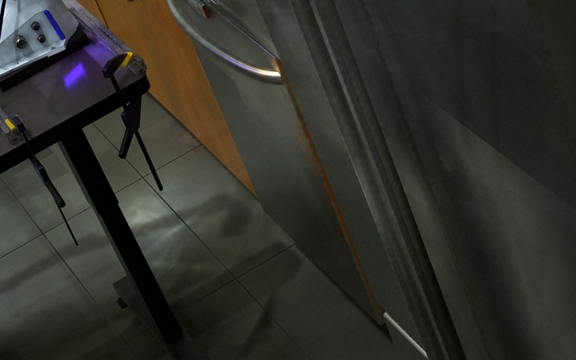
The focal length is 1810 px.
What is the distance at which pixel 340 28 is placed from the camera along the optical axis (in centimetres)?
207.8

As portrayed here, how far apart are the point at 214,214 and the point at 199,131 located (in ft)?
0.71

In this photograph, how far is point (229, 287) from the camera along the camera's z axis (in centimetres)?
427.6

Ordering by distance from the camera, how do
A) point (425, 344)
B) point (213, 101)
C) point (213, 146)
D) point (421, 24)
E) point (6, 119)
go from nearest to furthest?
point (421, 24), point (425, 344), point (6, 119), point (213, 101), point (213, 146)

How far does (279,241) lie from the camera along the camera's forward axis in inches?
171.65

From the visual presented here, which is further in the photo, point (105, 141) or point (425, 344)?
point (105, 141)

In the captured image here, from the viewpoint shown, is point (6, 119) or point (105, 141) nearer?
point (6, 119)

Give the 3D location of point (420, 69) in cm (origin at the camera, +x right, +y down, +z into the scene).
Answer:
(15.2, -12.6, 207.7)

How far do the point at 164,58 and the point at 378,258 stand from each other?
1841mm

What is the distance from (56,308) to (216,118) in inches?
24.60

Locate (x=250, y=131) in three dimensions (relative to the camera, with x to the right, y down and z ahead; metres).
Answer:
(-0.082, -0.106, 3.938)

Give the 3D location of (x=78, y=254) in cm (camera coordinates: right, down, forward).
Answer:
(-53.0, 19.0, 458.9)

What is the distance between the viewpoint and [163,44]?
4.41m

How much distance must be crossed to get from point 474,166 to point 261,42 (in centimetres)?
141.2

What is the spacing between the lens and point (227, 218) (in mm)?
4509

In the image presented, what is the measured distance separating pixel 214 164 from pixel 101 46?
1.14 meters

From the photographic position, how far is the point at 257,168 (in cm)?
407.7

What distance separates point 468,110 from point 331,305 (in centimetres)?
213.4

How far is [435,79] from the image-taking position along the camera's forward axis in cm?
204.5

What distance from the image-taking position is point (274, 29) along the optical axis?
258.8 cm

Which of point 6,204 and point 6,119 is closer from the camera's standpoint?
point 6,119

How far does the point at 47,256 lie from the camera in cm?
463.0

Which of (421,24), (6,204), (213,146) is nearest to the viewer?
(421,24)
